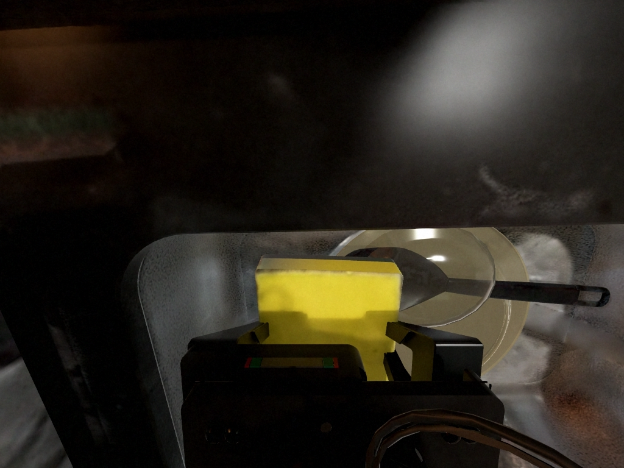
Can you tell how far the black serving spoon @ [524, 291] is from the camera?
[A] 0.114 meters
[B] 0.242 meters
Answer: B
What's the straight distance from the black serving spoon @ [524, 291] over to the spot at [600, 258]?
[A] 0.099 meters
[B] 0.206 meters
Answer: A
what's the real distance the spot at [167, 392] to the spot at [378, 297]
[A] 1.110 meters
[B] 0.341 meters
[C] 0.616 meters
[D] 0.189 meters
Answer: D
Which of these two is further from the camera: the spot at [189, 239], the spot at [600, 258]?
[A] the spot at [600, 258]
[B] the spot at [189, 239]
Answer: A
